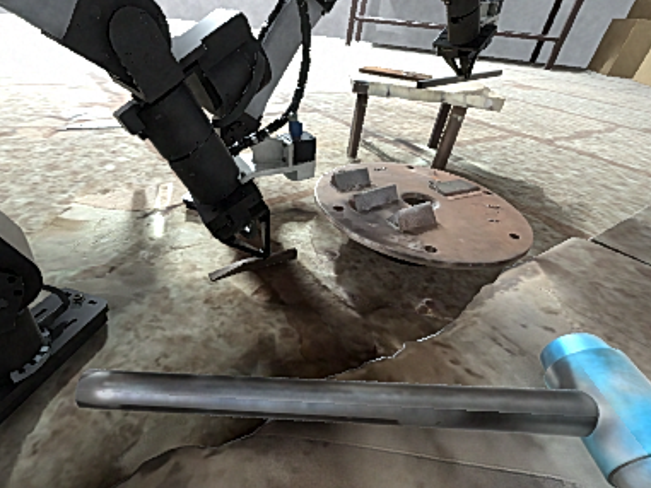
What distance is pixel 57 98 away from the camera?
109.0 centimetres

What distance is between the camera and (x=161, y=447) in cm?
27.7

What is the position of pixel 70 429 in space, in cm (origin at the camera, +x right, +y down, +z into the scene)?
(-22.9, 16.6, 27.4)

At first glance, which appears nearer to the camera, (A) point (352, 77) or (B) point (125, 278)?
(B) point (125, 278)

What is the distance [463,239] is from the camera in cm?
50.4

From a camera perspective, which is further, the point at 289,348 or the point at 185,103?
the point at 289,348

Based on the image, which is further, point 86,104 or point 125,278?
point 86,104

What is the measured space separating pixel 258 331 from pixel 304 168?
19.7 cm

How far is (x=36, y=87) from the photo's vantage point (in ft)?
3.812

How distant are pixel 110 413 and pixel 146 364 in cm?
5.9

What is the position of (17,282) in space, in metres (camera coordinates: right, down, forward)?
(-0.239, 0.030, 0.239)

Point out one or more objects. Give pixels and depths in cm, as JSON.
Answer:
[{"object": "small metal bar", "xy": [284, 255], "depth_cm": 52.3}, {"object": "hammer", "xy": [617, 413], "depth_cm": 22.0}]

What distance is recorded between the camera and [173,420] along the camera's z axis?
0.981ft

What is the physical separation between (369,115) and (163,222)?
3.286 ft

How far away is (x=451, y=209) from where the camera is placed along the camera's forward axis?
0.582m

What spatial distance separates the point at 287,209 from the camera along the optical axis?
674 mm

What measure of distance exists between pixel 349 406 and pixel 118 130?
0.998 meters

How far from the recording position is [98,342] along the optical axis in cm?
35.3
